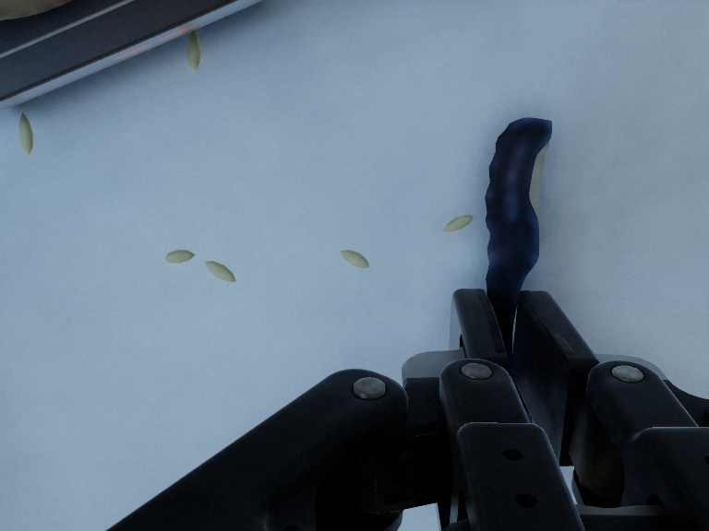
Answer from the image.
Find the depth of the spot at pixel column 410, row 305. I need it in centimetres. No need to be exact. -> Roughly 19 centimetres.
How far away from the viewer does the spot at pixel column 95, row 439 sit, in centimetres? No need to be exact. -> Roughly 20 centimetres.
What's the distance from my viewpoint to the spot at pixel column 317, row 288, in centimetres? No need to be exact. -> Its depth is about 19 centimetres.
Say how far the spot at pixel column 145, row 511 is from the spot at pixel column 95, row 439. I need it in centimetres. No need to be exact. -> Approximately 12 centimetres.
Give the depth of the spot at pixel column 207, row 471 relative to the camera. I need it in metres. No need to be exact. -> Depth: 0.10 metres.
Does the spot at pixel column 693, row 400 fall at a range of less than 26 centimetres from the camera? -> Yes.
